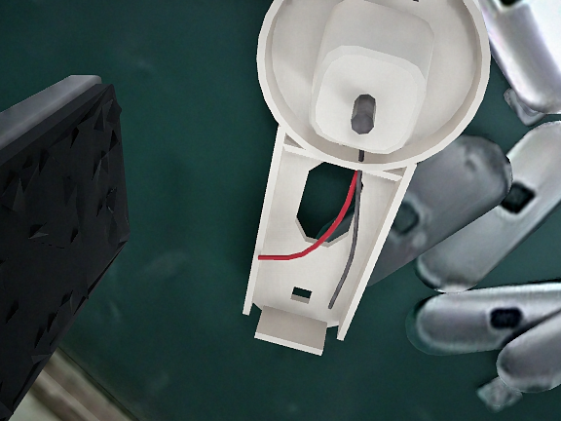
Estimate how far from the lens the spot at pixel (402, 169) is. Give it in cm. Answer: 14.6 cm
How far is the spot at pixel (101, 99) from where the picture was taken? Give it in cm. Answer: 8.7 cm
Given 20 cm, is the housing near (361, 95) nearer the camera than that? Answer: yes
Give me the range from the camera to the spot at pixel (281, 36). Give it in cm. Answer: 13.6 cm
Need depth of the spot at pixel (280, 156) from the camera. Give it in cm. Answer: 14.5 cm
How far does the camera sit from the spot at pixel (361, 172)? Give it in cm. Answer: 14.4 cm
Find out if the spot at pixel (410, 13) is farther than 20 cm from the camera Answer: no
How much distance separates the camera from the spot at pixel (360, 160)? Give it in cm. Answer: 14.3 cm
